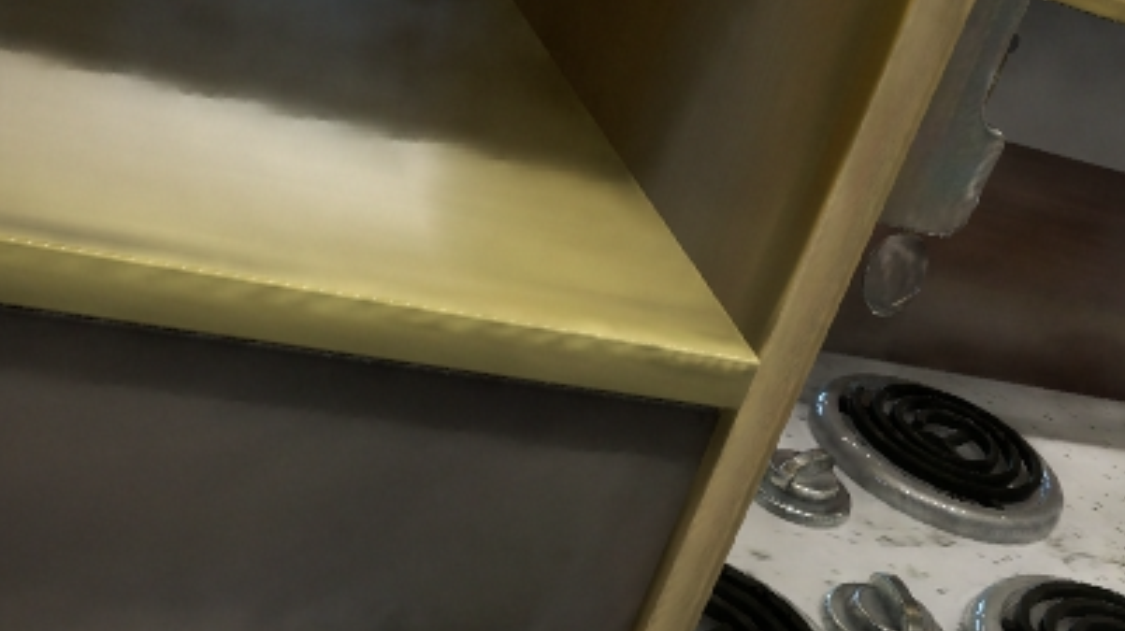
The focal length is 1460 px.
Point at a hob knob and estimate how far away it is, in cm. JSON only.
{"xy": [786, 472], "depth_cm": 62.9}
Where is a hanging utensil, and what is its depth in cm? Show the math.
Location: (890, 259)
Endpoints: (865, 302), (924, 244)
Size in the image = √((924 - 865)² + (302 - 244)²) = 83 px
Physical size ≈ 4.1 cm
Distance from the camera = focal length × physical size / size in the image = 1460 × 4.1 / 83 = 72.1 cm
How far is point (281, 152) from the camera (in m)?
0.30
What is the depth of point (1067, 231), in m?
0.82
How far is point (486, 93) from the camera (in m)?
0.38
